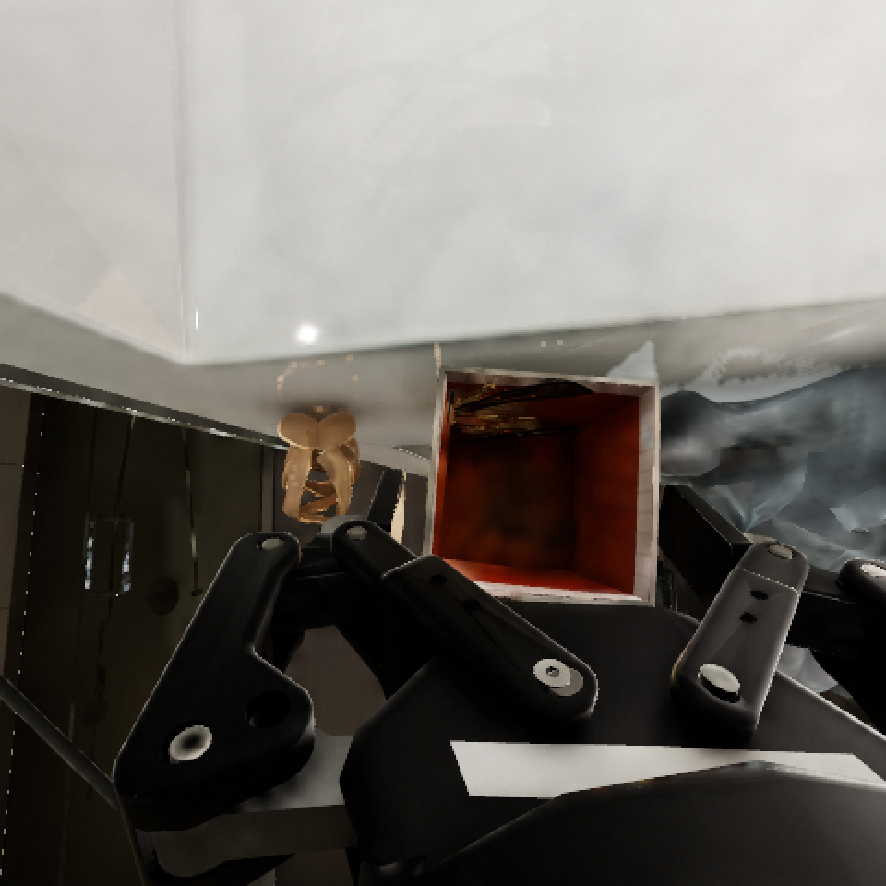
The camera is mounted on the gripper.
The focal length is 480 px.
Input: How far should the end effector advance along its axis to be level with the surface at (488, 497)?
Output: 2.2 in
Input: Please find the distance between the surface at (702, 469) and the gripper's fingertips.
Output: 2.7 in
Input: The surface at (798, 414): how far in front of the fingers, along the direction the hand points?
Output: 0.4 in
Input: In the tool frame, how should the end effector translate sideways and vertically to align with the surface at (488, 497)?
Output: left 0.4 in, down 1.3 in
